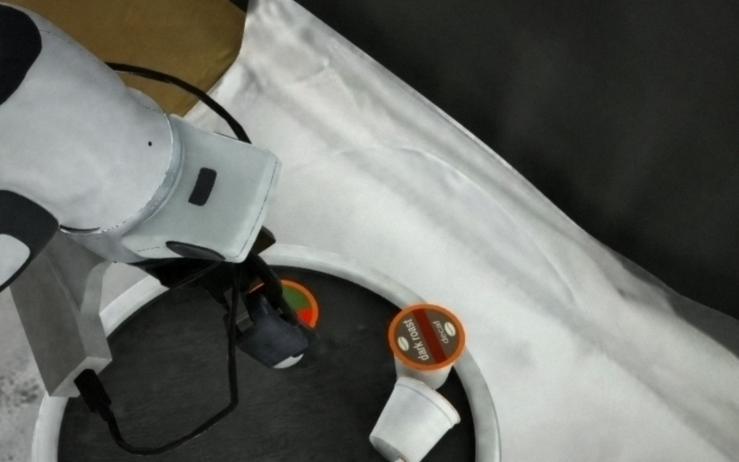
The coffee pod near (438, 333) is how far from the surface at (214, 55)? Answer in m.
0.50

Looking at this photo, is the coffee pod near (438, 333) or the surface at (550, 178) farther from where the picture was taken?
surface at (550, 178)

What's the distance between the surface at (635, 417) and the surface at (550, 178)? Answer in m.
0.20

Guess how far the surface at (635, 417) is from the lens. Answer in m.
1.43

